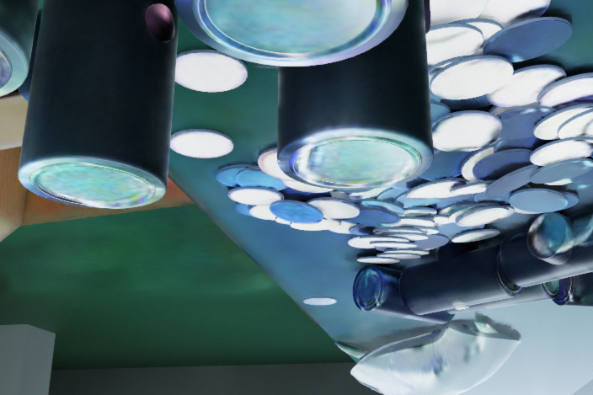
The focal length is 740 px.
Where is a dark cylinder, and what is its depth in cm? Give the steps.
Position in the image: (548, 256)
Opposite edges: (566, 216), (579, 274)
Size in the image = sqrt((579 - 566)^2 + (274 - 216)^2) = 59 px
Physical size ≈ 4.9 cm
Depth = focal length * physical size / size in the image = 740 * 4.9 / 59 = 61.5 cm
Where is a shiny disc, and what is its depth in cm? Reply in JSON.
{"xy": [476, 133], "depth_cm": 42.8}
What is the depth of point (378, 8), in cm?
15.1
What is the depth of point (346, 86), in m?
0.209
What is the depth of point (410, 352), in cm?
108.0
